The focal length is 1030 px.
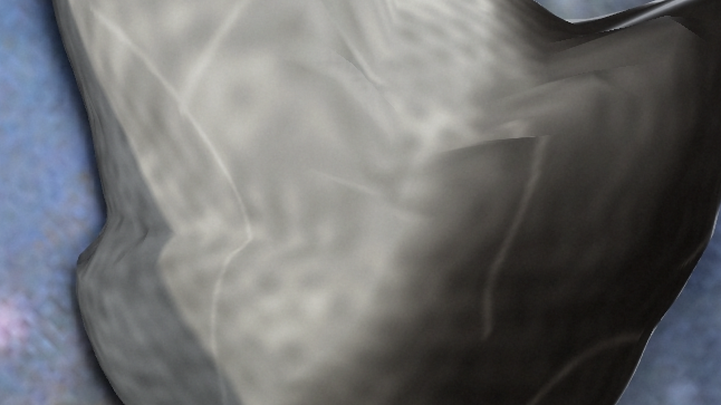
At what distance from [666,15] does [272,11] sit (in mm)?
36

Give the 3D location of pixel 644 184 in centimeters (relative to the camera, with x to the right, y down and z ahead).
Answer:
(2.6, -0.2, 9.4)

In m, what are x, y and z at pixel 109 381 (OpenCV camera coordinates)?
(-0.024, 0.017, 0.101)

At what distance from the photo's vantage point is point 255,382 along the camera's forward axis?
9.7 cm

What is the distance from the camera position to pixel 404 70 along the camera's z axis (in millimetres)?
94

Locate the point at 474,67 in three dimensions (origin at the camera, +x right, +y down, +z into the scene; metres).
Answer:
(0.011, -0.012, 0.095)

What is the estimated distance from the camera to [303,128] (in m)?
0.095

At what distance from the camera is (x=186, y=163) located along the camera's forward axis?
0.318 ft

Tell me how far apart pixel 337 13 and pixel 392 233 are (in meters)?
0.021

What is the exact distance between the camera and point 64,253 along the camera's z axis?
104mm

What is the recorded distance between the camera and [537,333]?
95mm

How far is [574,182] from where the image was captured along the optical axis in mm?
95

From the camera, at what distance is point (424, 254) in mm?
96

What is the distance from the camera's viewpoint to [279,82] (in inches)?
3.73
